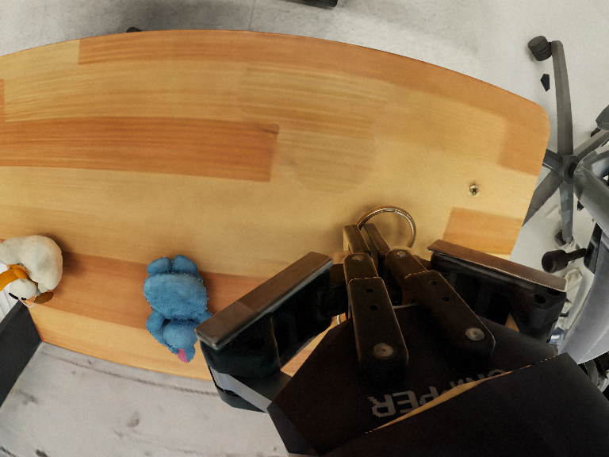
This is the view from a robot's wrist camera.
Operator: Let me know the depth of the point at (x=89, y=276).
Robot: 18.2 cm
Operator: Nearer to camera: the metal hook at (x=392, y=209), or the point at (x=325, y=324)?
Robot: the point at (x=325, y=324)
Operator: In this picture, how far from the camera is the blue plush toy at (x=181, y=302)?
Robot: 16.5 cm
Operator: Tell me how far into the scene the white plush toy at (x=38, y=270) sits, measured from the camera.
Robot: 14.6 cm
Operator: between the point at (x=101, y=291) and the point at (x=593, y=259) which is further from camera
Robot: the point at (x=593, y=259)
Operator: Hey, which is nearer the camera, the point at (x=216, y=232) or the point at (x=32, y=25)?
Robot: the point at (x=216, y=232)
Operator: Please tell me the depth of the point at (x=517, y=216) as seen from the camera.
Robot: 17.9 cm
